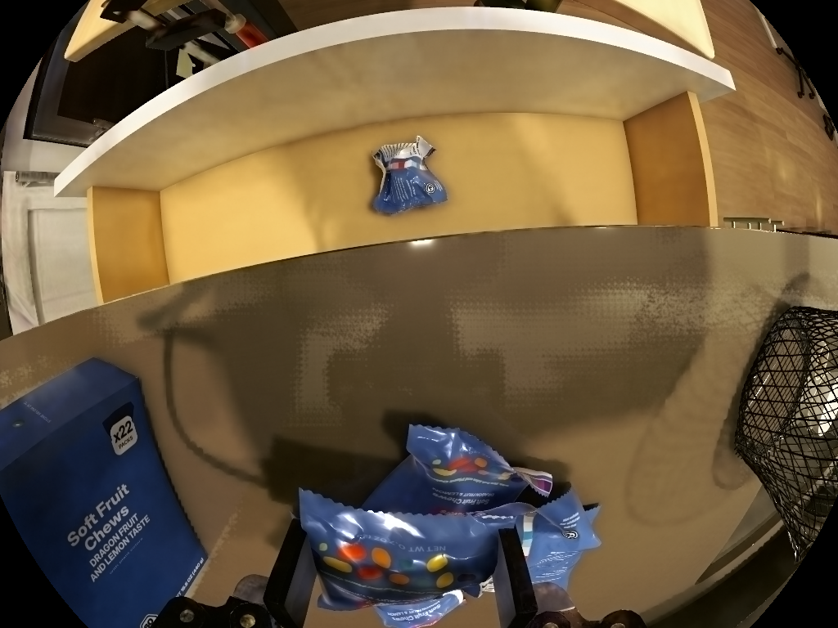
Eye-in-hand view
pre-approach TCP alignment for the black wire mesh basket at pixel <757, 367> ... Right by 210 millimetres, up by 42 millimetres.
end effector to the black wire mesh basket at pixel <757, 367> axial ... 24 millimetres.
